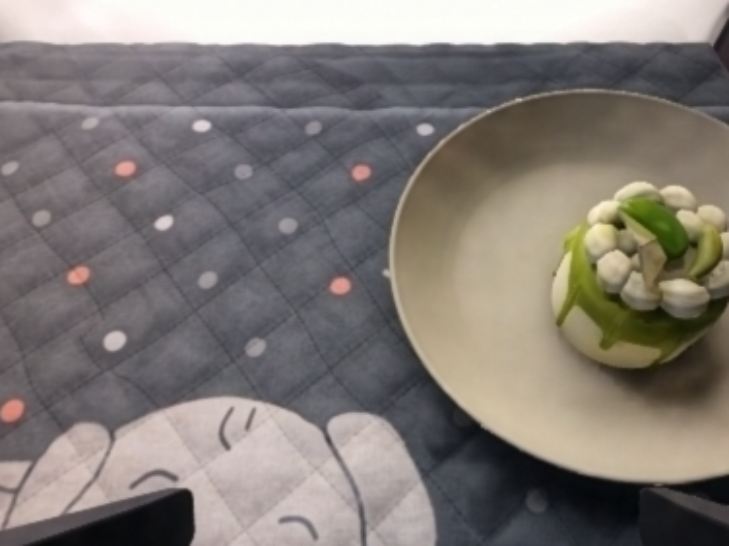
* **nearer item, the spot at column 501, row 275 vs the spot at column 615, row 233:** the spot at column 615, row 233
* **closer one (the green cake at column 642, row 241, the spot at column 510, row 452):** the green cake at column 642, row 241
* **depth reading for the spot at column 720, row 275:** 14.5 centimetres
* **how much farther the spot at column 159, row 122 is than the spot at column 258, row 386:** 9.9 centimetres
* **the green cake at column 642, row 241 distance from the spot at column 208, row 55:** 29.4 centimetres
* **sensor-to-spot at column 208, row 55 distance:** 34.1 centimetres
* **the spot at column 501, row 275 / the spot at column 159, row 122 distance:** 21.9 centimetres
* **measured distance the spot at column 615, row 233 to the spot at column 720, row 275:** 3.9 centimetres
